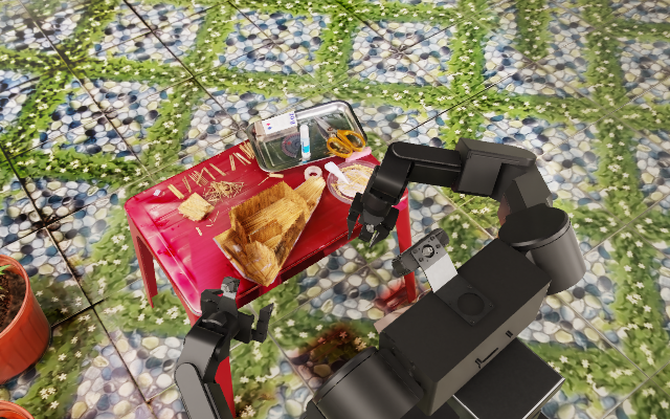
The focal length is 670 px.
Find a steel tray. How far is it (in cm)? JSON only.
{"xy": [347, 116], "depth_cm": 194.4}
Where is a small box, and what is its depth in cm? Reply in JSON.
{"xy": [269, 129], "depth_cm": 188.3}
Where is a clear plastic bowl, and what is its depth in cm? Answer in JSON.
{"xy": [331, 177], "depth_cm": 178.2}
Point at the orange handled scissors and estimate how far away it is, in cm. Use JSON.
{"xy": [344, 133], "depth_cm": 187.0}
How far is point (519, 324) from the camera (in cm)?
106.3
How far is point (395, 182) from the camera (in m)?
1.36
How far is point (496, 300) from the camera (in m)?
1.01
